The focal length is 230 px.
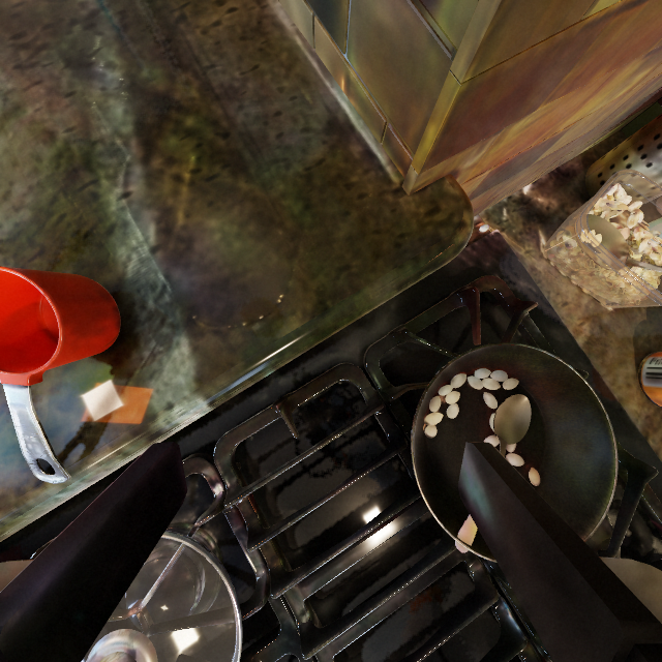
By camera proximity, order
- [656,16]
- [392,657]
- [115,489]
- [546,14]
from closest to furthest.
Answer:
[115,489], [546,14], [656,16], [392,657]

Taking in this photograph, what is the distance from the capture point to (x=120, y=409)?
0.463 ft

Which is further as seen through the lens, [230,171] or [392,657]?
[392,657]

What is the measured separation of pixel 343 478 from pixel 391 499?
0.222 feet

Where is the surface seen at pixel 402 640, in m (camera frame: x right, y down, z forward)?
(0.088, 0.380, 0.278)

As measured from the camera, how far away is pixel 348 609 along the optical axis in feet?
0.917

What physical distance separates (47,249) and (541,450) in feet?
1.567

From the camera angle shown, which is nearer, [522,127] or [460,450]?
[522,127]

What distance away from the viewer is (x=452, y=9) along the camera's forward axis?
93 mm

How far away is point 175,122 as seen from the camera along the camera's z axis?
168 mm

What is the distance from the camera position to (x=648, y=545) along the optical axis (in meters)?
0.301

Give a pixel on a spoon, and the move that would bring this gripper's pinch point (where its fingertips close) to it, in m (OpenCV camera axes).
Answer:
(517,416), offset (0.210, 0.056, 0.169)

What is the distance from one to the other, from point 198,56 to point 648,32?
0.303 m

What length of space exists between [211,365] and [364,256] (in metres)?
0.126

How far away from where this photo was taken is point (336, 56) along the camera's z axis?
162mm

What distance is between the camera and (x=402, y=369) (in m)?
0.317

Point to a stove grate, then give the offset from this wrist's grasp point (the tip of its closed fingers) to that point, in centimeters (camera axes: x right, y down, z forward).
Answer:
[444,561], offset (13.4, 23.0, 18.1)

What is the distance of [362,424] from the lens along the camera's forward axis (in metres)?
0.306

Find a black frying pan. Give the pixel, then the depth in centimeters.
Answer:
(575, 450), 24.0 centimeters

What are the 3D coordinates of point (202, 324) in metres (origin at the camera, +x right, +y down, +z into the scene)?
(-0.085, -0.004, 0.149)
